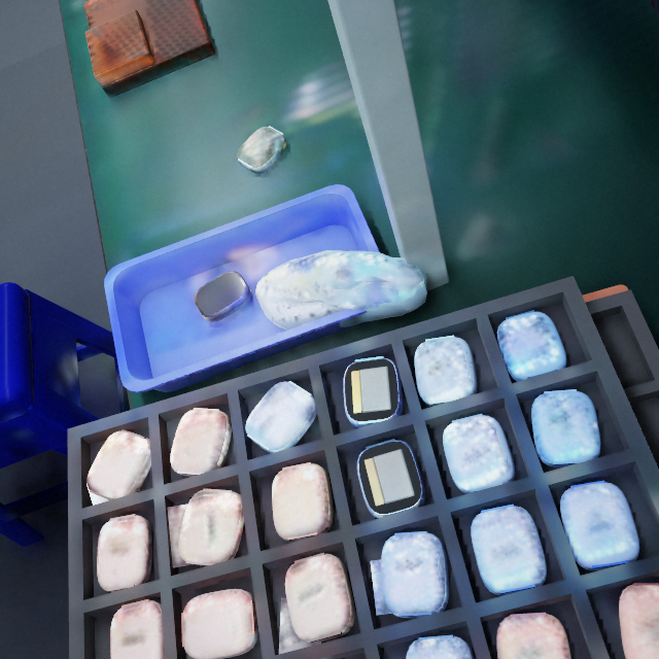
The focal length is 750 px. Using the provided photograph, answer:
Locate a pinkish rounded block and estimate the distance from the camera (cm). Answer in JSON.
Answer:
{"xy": [126, 469], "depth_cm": 60.0}

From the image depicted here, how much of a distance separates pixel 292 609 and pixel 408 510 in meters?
0.104

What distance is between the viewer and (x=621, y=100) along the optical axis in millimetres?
783

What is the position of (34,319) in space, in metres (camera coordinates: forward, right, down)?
(1.335, -0.522, -0.017)

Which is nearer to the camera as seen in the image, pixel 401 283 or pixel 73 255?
pixel 401 283

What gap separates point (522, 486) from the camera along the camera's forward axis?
0.520 m

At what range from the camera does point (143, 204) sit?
0.876 meters

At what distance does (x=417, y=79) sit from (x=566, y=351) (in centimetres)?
42.8

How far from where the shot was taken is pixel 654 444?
575mm

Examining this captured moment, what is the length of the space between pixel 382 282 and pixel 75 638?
376 millimetres

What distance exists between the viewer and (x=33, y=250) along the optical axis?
6.680 ft

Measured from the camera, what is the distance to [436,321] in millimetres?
597

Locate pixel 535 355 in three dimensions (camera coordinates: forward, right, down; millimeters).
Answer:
(563, 154, 20)

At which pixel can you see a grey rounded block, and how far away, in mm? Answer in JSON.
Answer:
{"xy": [211, 307], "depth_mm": 756}

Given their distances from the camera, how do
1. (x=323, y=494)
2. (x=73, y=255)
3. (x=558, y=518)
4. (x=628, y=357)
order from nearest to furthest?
(x=558, y=518) → (x=323, y=494) → (x=628, y=357) → (x=73, y=255)

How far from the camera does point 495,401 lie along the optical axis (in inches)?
21.88

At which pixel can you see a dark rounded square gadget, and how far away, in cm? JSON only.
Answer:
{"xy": [382, 400], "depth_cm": 57.9}

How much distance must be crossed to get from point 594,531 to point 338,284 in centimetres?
30.7

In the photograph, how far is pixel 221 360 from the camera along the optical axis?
694 mm

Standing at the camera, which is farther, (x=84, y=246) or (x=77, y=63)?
(x=84, y=246)
